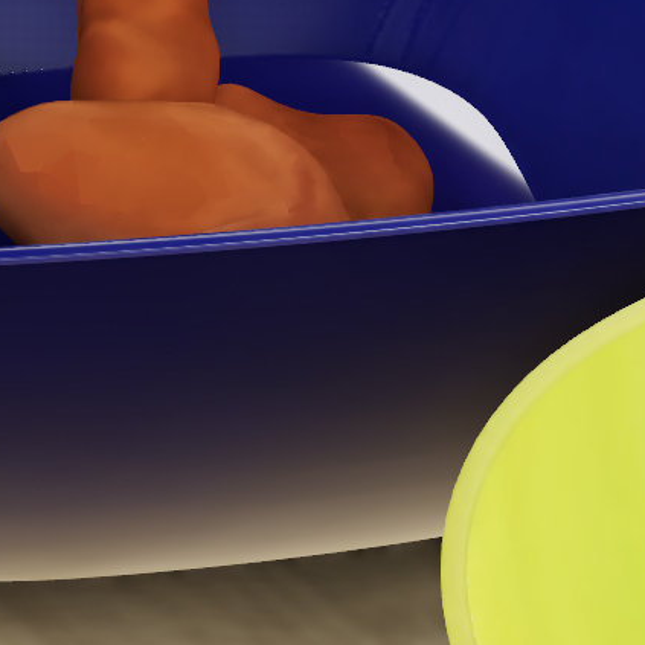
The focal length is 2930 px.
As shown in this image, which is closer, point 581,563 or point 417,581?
point 581,563

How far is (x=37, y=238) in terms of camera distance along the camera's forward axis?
1.073 feet

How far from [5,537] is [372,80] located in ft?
0.463

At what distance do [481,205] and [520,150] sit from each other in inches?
0.56

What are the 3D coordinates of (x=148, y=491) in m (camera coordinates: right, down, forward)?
(-0.017, 0.017, 0.294)

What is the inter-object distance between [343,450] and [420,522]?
0.033 m

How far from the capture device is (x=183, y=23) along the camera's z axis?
1.173 ft

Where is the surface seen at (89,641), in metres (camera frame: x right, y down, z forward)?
(-0.027, 0.037, 0.340)

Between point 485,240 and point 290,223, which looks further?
point 290,223

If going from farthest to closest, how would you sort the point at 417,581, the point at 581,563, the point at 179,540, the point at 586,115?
the point at 586,115, the point at 417,581, the point at 179,540, the point at 581,563

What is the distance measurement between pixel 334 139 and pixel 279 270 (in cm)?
11.6

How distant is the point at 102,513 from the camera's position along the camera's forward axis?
0.978 ft

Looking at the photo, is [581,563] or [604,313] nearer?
[581,563]

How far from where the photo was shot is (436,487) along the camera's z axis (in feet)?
1.006

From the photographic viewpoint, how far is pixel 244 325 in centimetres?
26.8

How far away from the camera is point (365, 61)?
16.94 inches

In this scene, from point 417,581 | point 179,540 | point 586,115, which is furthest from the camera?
point 586,115

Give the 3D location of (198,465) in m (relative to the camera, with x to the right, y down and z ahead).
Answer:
(-0.012, 0.014, 0.289)

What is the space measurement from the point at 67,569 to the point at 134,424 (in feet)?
0.162

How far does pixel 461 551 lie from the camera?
23.0 cm

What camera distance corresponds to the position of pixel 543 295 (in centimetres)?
27.4

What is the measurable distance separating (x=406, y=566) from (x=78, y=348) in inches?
3.73

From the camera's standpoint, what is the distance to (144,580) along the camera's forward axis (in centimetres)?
34.9
